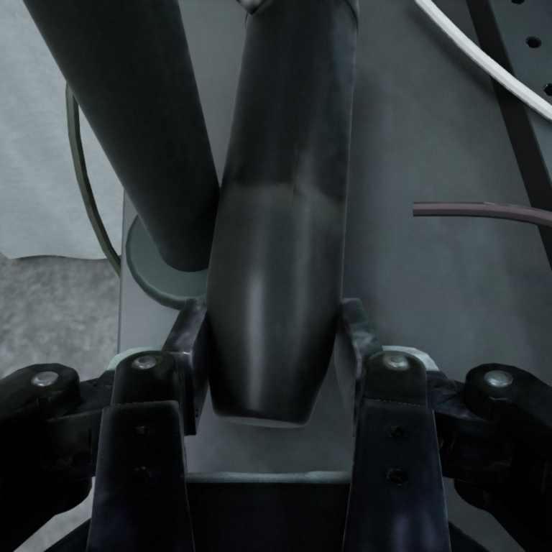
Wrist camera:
Q1. At what distance from the camera does the black cylinder near (x=285, y=219) appear?
A1. 13.1cm

Q2. Say the depth of pixel (x=483, y=453).
A2. 9.5cm

Q3. Tell me the distance between the camera and pixel (x=392, y=473).
A3. 6.6cm

Q4. What's the distance from my viewpoint to pixel (x=398, y=12)?
A4. 23.8cm

